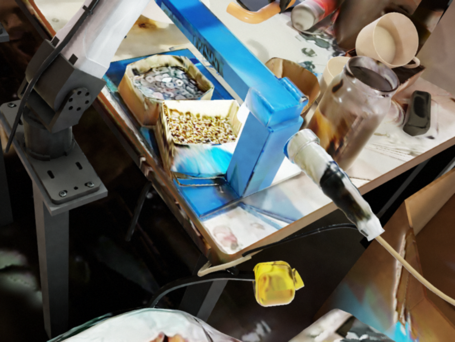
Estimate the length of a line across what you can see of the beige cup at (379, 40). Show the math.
True span ≈ 12.4 cm
Opposite edges: (356, 40), (418, 40)
Span in the image = 418 − 356 = 62 px
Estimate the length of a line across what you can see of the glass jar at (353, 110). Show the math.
True span ≈ 9.9 cm
Opposite edges: (325, 91), (378, 127)
Span in the image = √((378 − 325)² + (127 − 91)²) = 64 px
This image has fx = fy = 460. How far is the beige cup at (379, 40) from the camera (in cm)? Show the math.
Depth = focal length × true span / span in the image = 460 × 12.4 / 62 = 92.0 cm
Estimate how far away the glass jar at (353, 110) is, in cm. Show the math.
Depth = focal length × true span / span in the image = 460 × 9.9 / 64 = 71.2 cm
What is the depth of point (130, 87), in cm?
73.0
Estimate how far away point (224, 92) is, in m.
0.844
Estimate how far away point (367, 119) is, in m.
0.693
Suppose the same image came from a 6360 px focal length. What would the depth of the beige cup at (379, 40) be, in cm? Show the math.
Depth = focal length × true span / span in the image = 6360 × 12.4 / 62 = 1272.0 cm
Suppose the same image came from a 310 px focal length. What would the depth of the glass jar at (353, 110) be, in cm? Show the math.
Depth = focal length × true span / span in the image = 310 × 9.9 / 64 = 48.0 cm
